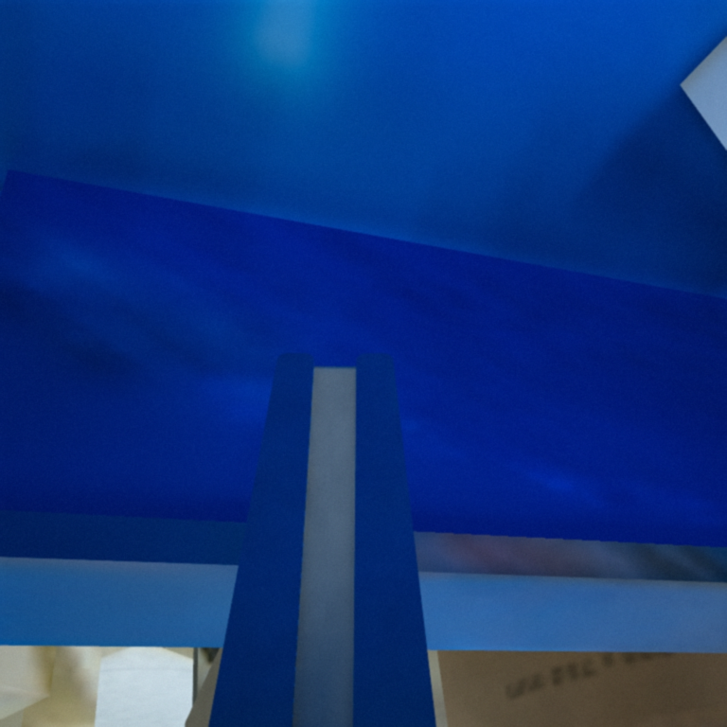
<question>Tell me the distance from the camera to the spot at pixel (312, 529). Reply in plain English.</question>
<answer>Along the camera's viewing axis, the spot at pixel (312, 529) is 8.0 cm out.</answer>
<question>Tell me the distance from the camera to the spot at pixel (325, 507). Reply in plain English.</question>
<answer>Along the camera's viewing axis, the spot at pixel (325, 507) is 8.1 cm out.</answer>
<question>Tell me the distance from the camera to the spot at pixel (420, 482). Reply in plain English.</question>
<answer>Along the camera's viewing axis, the spot at pixel (420, 482) is 23.7 cm out.</answer>
<question>Tell me the distance from the camera to the spot at pixel (97, 117). Reply in plain English.</question>
<answer>Along the camera's viewing axis, the spot at pixel (97, 117) is 26.0 cm out.</answer>
<question>Tell me the distance from the camera to the spot at pixel (402, 578). Reply in plain English.</question>
<answer>Along the camera's viewing axis, the spot at pixel (402, 578) is 7.5 cm out.</answer>
<question>Tell me the distance from the camera to the spot at pixel (381, 138). Reply in plain English.</question>
<answer>Along the camera's viewing axis, the spot at pixel (381, 138) is 27.8 cm out.</answer>
